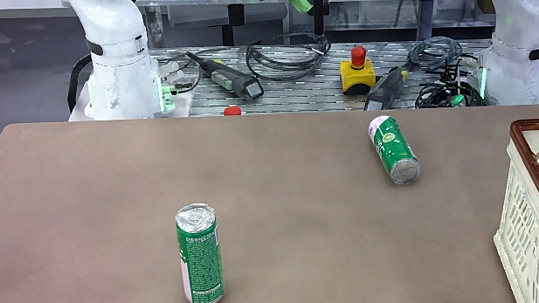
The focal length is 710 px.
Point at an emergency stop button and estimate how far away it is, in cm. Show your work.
Position in the image: (362, 73)
Opposite edges: (340, 83), (372, 64)
Apparent size = √((372 - 340)² + (83 - 64)²) = 37 px
True size ≈ 8.4 cm
Distance from the camera = focal length · true size / apparent size = 710 · 8.4 / 37 = 161.2 cm
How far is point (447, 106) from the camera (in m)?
1.50
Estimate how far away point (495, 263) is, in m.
0.99
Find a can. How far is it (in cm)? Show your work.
Position in the image: (392, 154)
Opposite edges: (380, 156), (407, 142)
Apparent size = √((407 - 380)² + (156 - 142)²) = 30 px
True size ≈ 5.1 cm
Distance from the camera = focal length · true size / apparent size = 710 · 5.1 / 30 = 120.7 cm
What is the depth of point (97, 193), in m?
1.12
